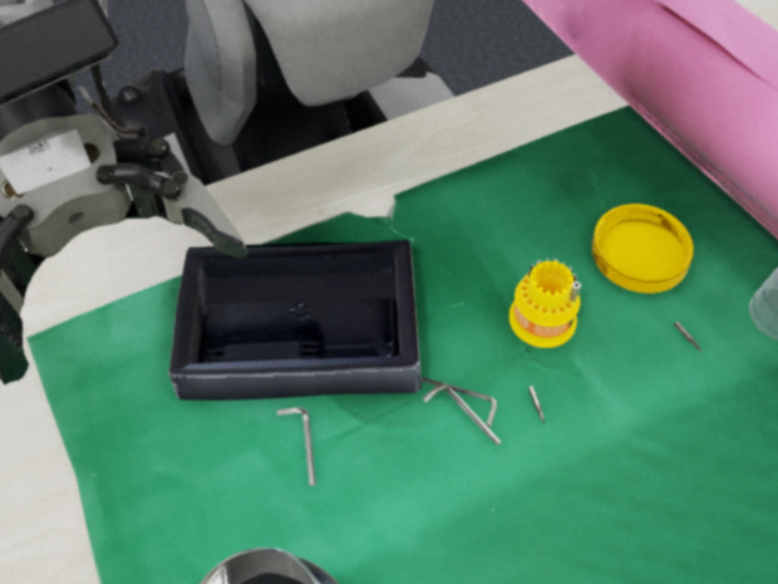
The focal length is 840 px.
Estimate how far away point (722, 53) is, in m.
0.689
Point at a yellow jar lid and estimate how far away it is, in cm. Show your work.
Position in the image: (641, 273)
Opposite edges: (593, 236), (691, 260)
Span in the image = √((691 - 593)² + (260 - 236)²) = 101 px
Physical span ≈ 7.9 cm
Depth = focal length × physical span / span in the image = 840 × 7.9 / 101 = 65.7 cm
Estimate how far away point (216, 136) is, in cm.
116.4
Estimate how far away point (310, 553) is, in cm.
55.6
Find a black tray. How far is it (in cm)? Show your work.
Position in the image: (323, 308)
Opposite edges: (174, 325), (416, 315)
Span in the image = √((416 - 174)² + (325 - 315)²) = 242 px
Physical span ≈ 18.0 cm
Depth = focal length × physical span / span in the image = 840 × 18.0 / 242 = 62.5 cm
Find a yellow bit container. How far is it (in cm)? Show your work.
Position in the image: (535, 315)
Opposite edges: (534, 346), (559, 262)
Span in the image = √((559 - 534)² + (346 - 262)²) = 88 px
Physical span ≈ 6.9 cm
Depth = focal length × physical span / span in the image = 840 × 6.9 / 88 = 65.9 cm
